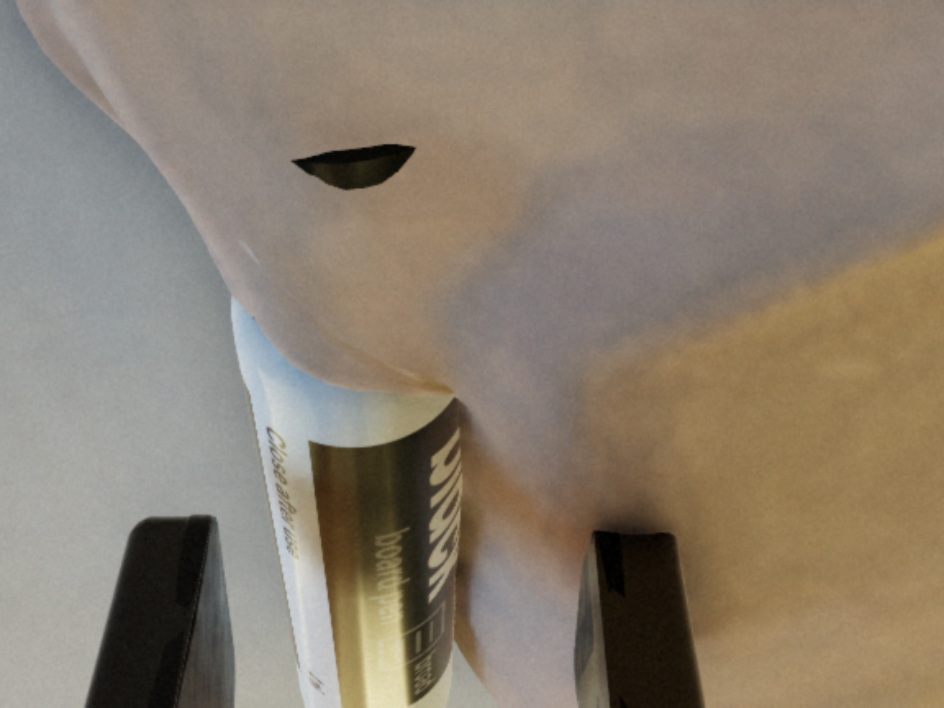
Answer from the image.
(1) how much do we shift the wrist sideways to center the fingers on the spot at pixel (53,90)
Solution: Left: 2.4cm
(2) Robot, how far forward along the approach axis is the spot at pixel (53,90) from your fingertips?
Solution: 1.1cm
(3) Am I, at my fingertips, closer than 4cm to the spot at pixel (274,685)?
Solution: No
